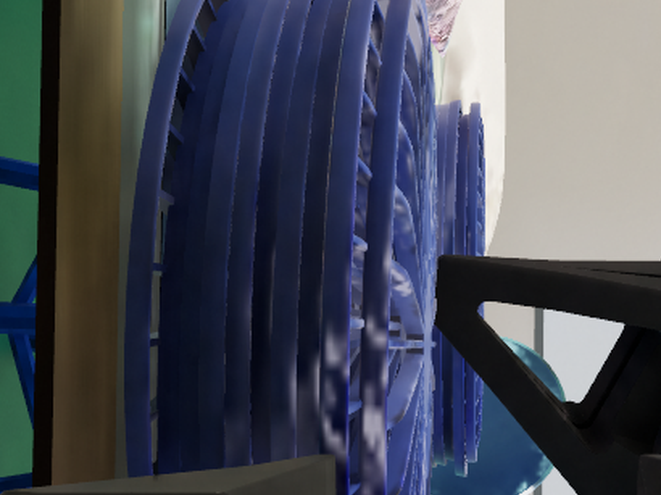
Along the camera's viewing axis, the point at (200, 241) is two hundred three millimetres out.
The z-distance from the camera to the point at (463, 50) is nine hundred ninety-three millimetres.
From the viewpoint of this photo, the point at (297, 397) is one hundred ninety-seven millimetres away.
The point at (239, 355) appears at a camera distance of one hundred ninety-eight millimetres.
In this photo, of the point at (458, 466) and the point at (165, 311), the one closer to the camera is the point at (165, 311).
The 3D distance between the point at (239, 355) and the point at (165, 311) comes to fifteen millimetres.
